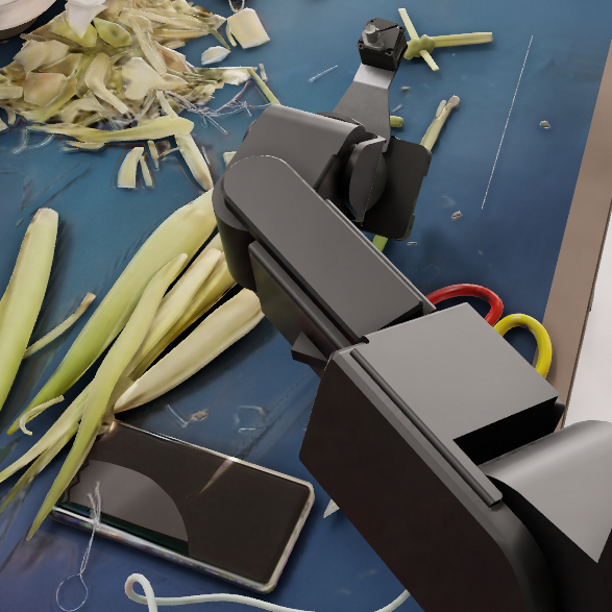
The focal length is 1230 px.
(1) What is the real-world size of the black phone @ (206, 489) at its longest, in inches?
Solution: 6.3 inches
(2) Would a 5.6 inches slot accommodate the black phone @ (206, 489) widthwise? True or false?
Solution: true
